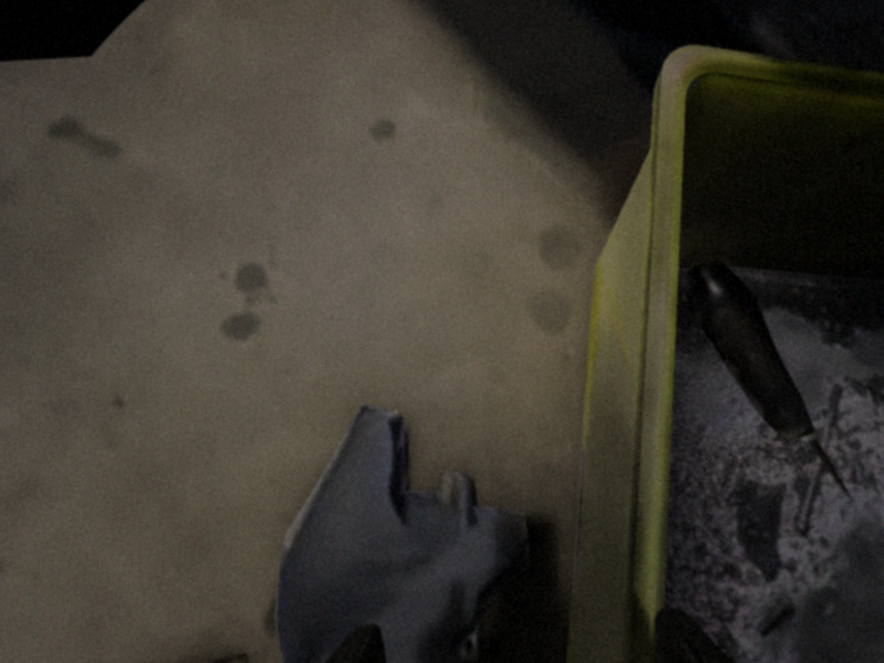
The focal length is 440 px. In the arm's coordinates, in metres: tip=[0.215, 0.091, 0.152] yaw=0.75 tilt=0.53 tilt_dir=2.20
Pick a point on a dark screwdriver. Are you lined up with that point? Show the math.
Dark screwdriver: pixel (745, 358)
Spot straight below the gripper: (491, 509)
Offset right in the image ≈ 0.169 m
Offset up in the image ≈ 0.086 m
Image right, in the arm's axes = (cos(yaw), sin(yaw)) = (cos(0.75), sin(0.75)) = (0.732, 0.682)
Image up, in the arm's axes = (-sin(yaw), cos(yaw)) = (-0.682, 0.732)
Move = offset right × image right + offset up × image up = 0.169 × (0.732, 0.682) + 0.086 × (-0.682, 0.732) = (0.065, 0.178) m
Goal = tip + move = (0.215, 0.091) + (0.065, 0.178) = (0.280, 0.269) m
Length of the move = √(0.065² + 0.178²) = 0.189 m
Lined up (within 0.02 m)? 0.189 ≥ 0.02, so no
